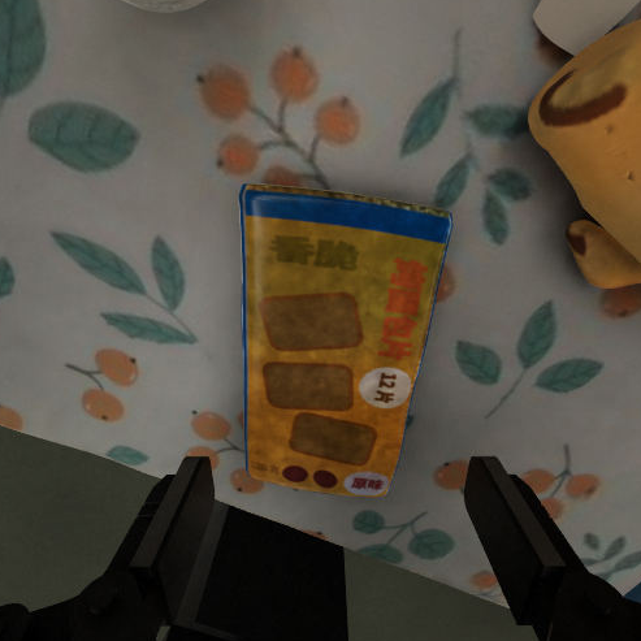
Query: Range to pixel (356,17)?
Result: 5.3 inches
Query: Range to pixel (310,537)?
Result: 15.2 inches
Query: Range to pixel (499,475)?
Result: 4.0 inches
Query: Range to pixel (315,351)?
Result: 6.1 inches
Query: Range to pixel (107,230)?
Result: 6.5 inches
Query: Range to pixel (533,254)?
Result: 6.6 inches
